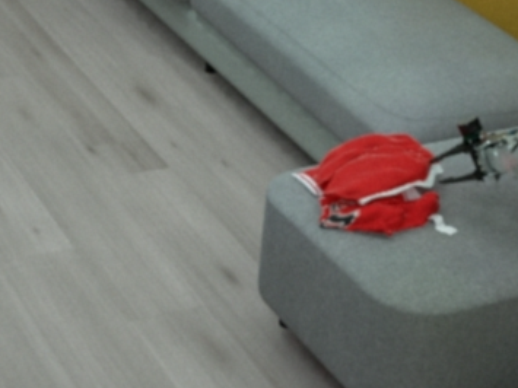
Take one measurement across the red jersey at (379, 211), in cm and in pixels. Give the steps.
Physical span ≈ 22.0 cm
Endpoints: (321, 213), (439, 210)
Apparent span = sqrt((439 - 321)^2 + (213 - 210)^2) = 118 px
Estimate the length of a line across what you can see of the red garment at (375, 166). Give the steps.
Physical span ≈ 23.7 cm
Endpoints: (313, 182), (431, 153)
Apparent span = sqrt((431 - 313)^2 + (182 - 153)^2) = 122 px
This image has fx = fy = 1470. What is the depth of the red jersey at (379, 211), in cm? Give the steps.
Depth = focal length * physical span / apparent span = 1470 * 22.0 / 118 = 274.1 cm
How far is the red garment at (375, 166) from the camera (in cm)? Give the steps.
Depth = focal length * physical span / apparent span = 1470 * 23.7 / 122 = 285.6 cm
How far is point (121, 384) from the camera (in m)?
2.807
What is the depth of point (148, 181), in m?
3.554
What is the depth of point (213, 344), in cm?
295.5
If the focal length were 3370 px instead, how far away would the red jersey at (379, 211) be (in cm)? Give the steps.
Depth = focal length * physical span / apparent span = 3370 * 22.0 / 118 = 628.3 cm
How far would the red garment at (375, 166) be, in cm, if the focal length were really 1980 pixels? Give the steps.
Depth = focal length * physical span / apparent span = 1980 * 23.7 / 122 = 384.6 cm
